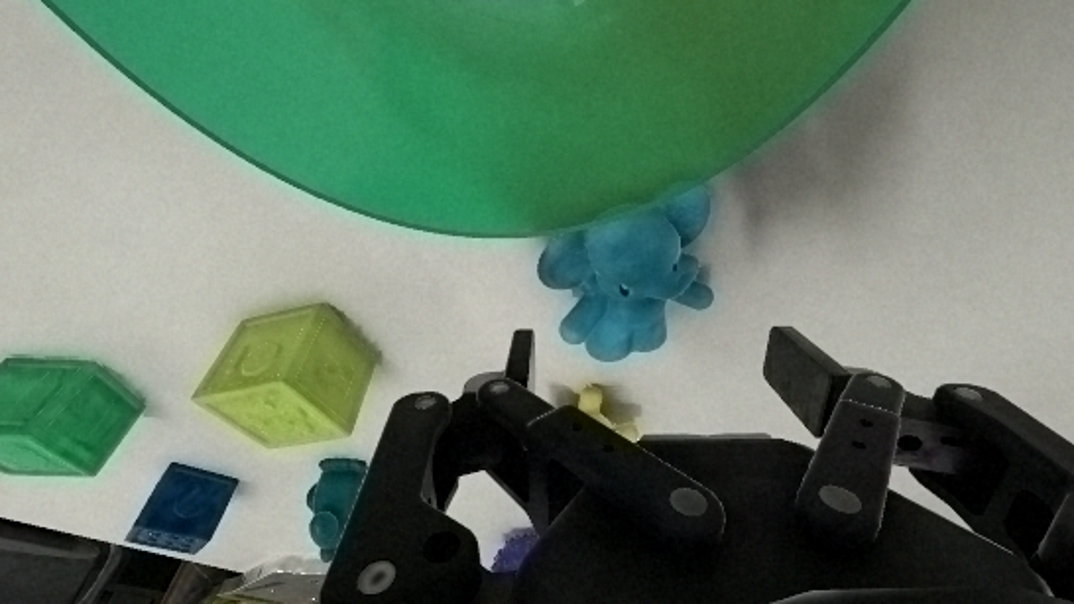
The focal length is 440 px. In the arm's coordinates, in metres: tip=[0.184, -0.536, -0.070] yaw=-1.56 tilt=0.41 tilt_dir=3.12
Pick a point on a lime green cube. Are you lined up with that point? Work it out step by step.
Lime green cube: at (288, 362)
Where the gripper would land: (636, 296)
Error right in the image ≈ -0.163 m
Error up in the image ≈ -0.035 m
Image right, in the arm's axes = (cos(yaw), sin(yaw)) = (cos(-1.56), sin(-1.56)) = (0.011, -1.000)
Image up, in the arm's axes = (-sin(yaw), cos(yaw)) = (1.000, 0.011)
Move = error right × image right + error up × image up = -0.163 × (0.011, -1.000) + (-0.035) × (1.000, 0.011) = (-0.037, 0.163) m
Target = tip + move = (0.184, -0.536) + (-0.037, 0.163) = (0.147, -0.373) m
Length of the move = √((-0.037)² + 0.163²) = 0.167 m
Lined up (within 0.02 m)? 0.167 ≥ 0.02, so no
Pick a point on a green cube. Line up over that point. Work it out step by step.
Green cube: at (67, 435)
Where the gripper would land: (636, 296)
Error right in the image ≈ -0.328 m
Error up in the image ≈ -0.103 m
Image right, in the arm's axes = (cos(yaw), sin(yaw)) = (cos(-1.56), sin(-1.56)) = (0.011, -1.000)
Image up, in the arm's axes = (-sin(yaw), cos(yaw)) = (1.000, 0.011)
Move = error right × image right + error up × image up = -0.328 × (0.011, -1.000) + (-0.103) × (1.000, 0.011) = (-0.107, 0.327) m
Target = tip + move = (0.184, -0.536) + (-0.107, 0.327) = (0.077, -0.209) m
Length of the move = √((-0.107)² + 0.327²) = 0.344 m
Lined up to begin with (within 0.02 m)? 0.344 ≥ 0.02, so no
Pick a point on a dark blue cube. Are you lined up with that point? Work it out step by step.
Dark blue cube: at (187, 516)
Where the gripper would land: (636, 296)
Error right in the image ≈ -0.348 m
Error up in the image ≈ -0.247 m
Image right, in the arm's axes = (cos(yaw), sin(yaw)) = (cos(-1.56), sin(-1.56)) = (0.011, -1.000)
Image up, in the arm's axes = (-sin(yaw), cos(yaw)) = (1.000, 0.011)
Move = error right × image right + error up × image up = -0.348 × (0.011, -1.000) + (-0.247) × (1.000, 0.011) = (-0.251, 0.345) m
Target = tip + move = (0.184, -0.536) + (-0.251, 0.345) = (-0.067, -0.191) m
Length of the move = √((-0.251)² + 0.345²) = 0.427 m
Lined up (within 0.02 m)? 0.427 ≥ 0.02, so no
